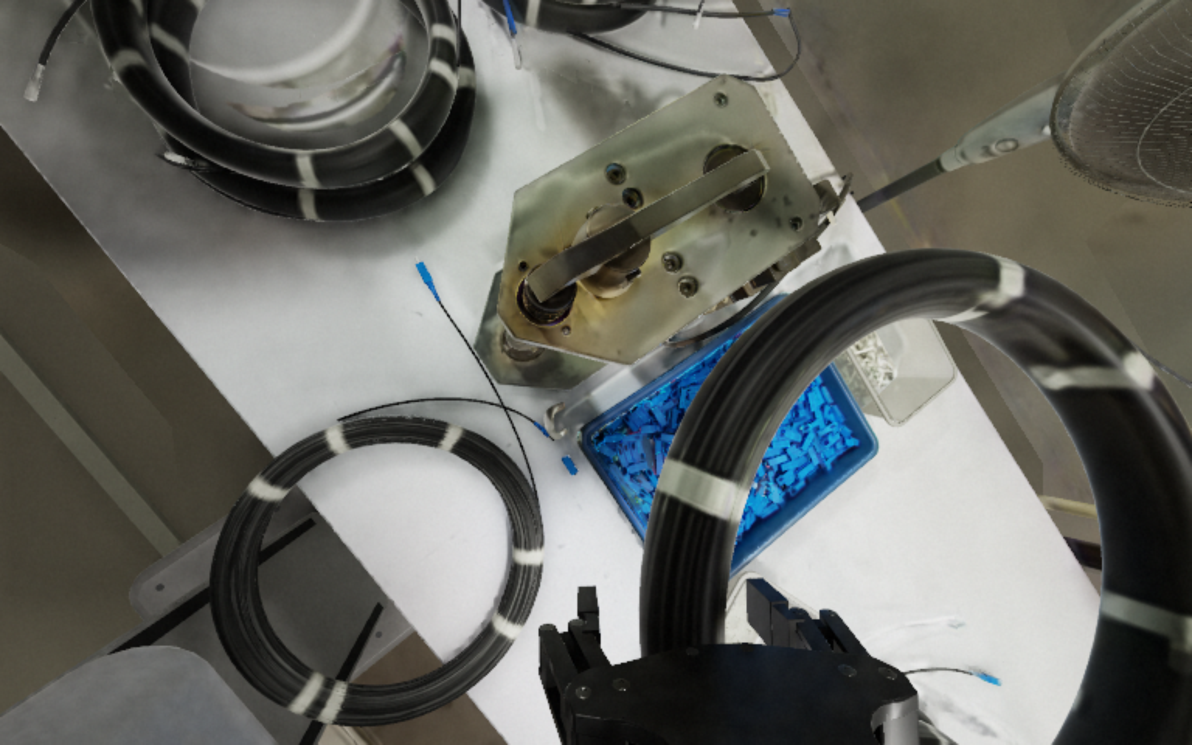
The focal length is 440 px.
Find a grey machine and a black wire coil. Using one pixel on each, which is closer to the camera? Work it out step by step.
Grey machine: pixel (635, 227), depth ~ 24.1 cm
Black wire coil: pixel (331, 696), depth ~ 41.0 cm
Comparison: 24.1 < 41.0
Closer to the camera: grey machine
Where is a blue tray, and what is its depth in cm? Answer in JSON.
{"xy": [837, 469], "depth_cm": 54.2}
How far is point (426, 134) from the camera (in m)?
0.422
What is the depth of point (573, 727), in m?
0.101
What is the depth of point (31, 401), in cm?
94.9
